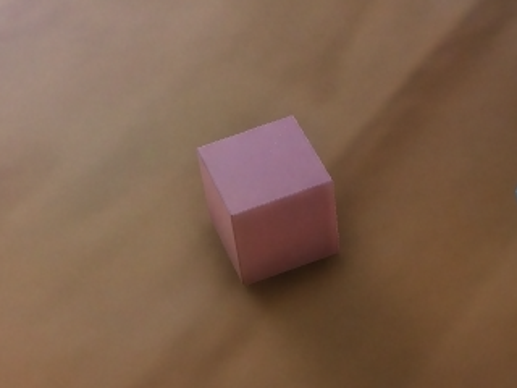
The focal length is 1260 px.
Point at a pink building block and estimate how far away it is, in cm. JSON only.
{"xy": [275, 173], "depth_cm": 34.9}
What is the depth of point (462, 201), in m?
0.370
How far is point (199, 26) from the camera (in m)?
0.446
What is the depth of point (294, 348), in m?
0.346
